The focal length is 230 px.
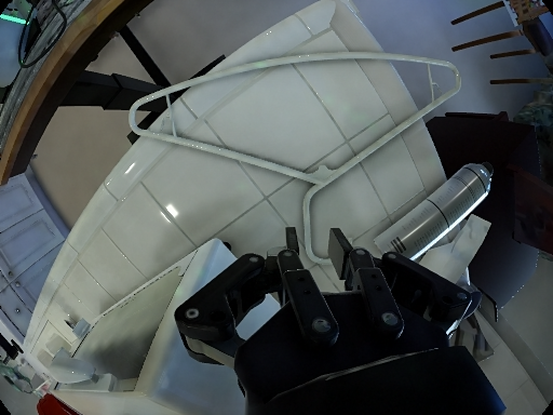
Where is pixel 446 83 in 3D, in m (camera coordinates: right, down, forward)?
(1.017, -0.739, 0.984)

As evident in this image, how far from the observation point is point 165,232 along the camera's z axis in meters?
0.276

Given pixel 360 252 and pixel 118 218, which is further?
pixel 118 218

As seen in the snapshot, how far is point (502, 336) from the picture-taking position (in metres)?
0.249

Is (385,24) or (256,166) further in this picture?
(385,24)

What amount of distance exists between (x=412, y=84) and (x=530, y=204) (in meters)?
0.895

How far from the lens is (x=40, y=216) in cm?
104.1

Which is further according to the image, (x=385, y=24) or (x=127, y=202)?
(x=385, y=24)

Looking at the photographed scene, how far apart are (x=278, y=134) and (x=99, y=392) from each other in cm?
29.3

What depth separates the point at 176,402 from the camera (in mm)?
92

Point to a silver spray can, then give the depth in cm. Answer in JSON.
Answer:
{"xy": [414, 228], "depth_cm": 23.3}

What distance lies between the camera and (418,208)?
24.6cm

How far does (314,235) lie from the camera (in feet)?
0.915

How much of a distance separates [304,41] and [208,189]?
0.646ft

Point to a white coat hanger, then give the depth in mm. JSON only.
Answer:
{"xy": [325, 176], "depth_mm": 248}

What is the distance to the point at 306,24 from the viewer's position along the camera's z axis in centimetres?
19.3

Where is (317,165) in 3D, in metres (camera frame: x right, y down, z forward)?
(0.045, -0.046, 0.250)

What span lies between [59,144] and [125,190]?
5.167 feet

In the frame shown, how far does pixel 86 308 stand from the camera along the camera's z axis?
337mm
